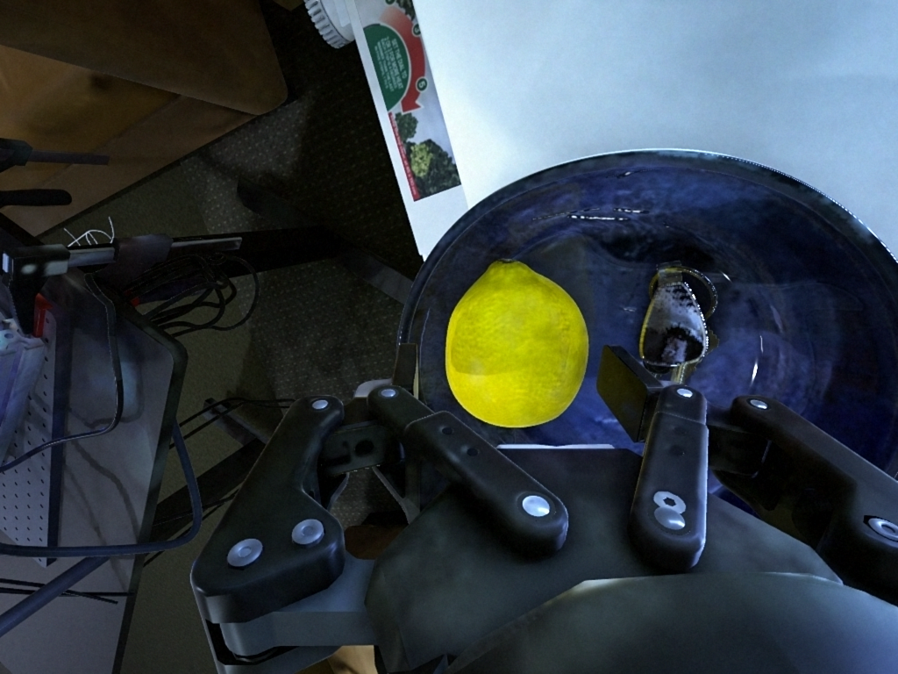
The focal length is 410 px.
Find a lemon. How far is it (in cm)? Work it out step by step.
Pixel: (490, 352)
Opposite edges: (476, 416), (556, 284)
Size in the image = √((556 − 476)² + (416 − 284)²) = 154 px
True size ≈ 6.6 cm
Distance = focal length × true size ÷ size in the image = 410 × 6.6 ÷ 154 = 17.6 cm
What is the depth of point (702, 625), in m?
0.036
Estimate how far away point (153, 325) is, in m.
0.404
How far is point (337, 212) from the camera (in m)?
1.102
